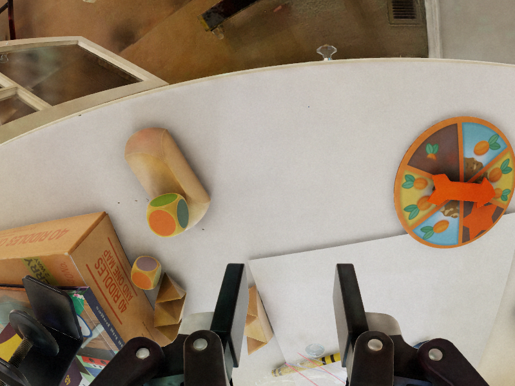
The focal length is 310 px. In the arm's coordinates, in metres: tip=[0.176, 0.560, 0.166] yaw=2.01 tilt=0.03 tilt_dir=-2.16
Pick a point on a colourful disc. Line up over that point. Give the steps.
Colourful disc: pixel (475, 173)
Where the gripper would land: (293, 199)
Gap right in the image ≈ 0.122 m
Gap up in the image ≈ 0.023 m
Image right, in the arm's axes = (cos(yaw), sin(yaw)) = (cos(2.01), sin(2.01)) = (-0.425, 0.905)
Image up, in the arm's axes = (-sin(yaw), cos(yaw)) = (-0.905, -0.425)
Move = gap right · image right + gap up · image up = 0.122 · (-0.425, 0.905) + 0.023 · (-0.905, -0.425) = (-0.073, 0.101) m
Target = tip + move = (0.176, 0.560) + (-0.073, 0.101) = (0.103, 0.661) m
Distance to move = √((-0.073)² + 0.101²) = 0.125 m
Lined up before moving (within 0.02 m)? 0.125 ≥ 0.02, so no
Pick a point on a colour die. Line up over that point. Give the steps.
Colour die: pixel (166, 218)
Where the gripper would land: (293, 199)
Gap right in the image ≈ -0.067 m
Gap up in the image ≈ 0.010 m (measured in the arm's xy plane; from this camera angle, the point appears below the landing spot)
Image right, in the arm's axes = (cos(yaw), sin(yaw)) = (cos(2.01), sin(2.01)) = (-0.425, 0.905)
Image up, in the arm's axes = (-sin(yaw), cos(yaw)) = (-0.905, -0.425)
Move = gap right · image right + gap up · image up = -0.067 · (-0.425, 0.905) + 0.010 · (-0.905, -0.425) = (0.019, -0.065) m
Target = tip + move = (0.176, 0.560) + (0.019, -0.065) = (0.195, 0.495) m
Distance to move = √(0.019² + (-0.065)²) = 0.068 m
Lined up before moving (within 0.02 m)? 0.068 ≥ 0.02, so no
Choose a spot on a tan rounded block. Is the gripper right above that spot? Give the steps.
Tan rounded block: pixel (150, 150)
Where the gripper would land: (293, 199)
Gap right in the image ≈ -0.081 m
Gap up in the image ≈ 0.041 m
Image right, in the arm's axes = (cos(yaw), sin(yaw)) = (cos(2.01), sin(2.01)) = (-0.425, 0.905)
Image up, in the arm's axes = (-sin(yaw), cos(yaw)) = (-0.905, -0.425)
Move = gap right · image right + gap up · image up = -0.081 · (-0.425, 0.905) + 0.041 · (-0.905, -0.425) = (-0.003, -0.091) m
Target = tip + move = (0.176, 0.560) + (-0.003, -0.091) = (0.173, 0.469) m
Distance to move = √((-0.003)² + (-0.091)²) = 0.091 m
Lined up (within 0.02 m)? 0.091 ≥ 0.02, so no
